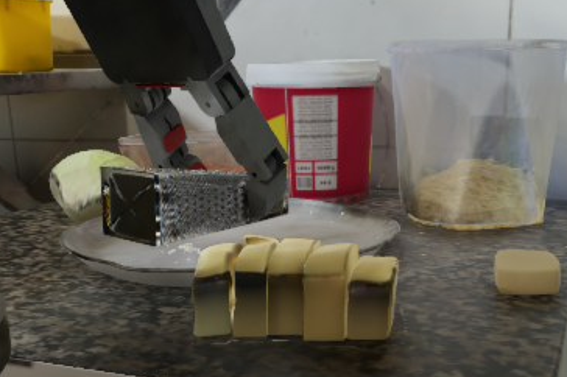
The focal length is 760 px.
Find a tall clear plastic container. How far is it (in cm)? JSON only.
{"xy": [464, 94], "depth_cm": 78.5}
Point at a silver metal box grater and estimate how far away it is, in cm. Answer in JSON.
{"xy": [156, 204], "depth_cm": 66.3}
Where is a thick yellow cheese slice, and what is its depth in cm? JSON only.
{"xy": [331, 285], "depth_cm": 51.6}
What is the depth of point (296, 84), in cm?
96.4
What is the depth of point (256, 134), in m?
0.694
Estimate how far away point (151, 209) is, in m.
0.676
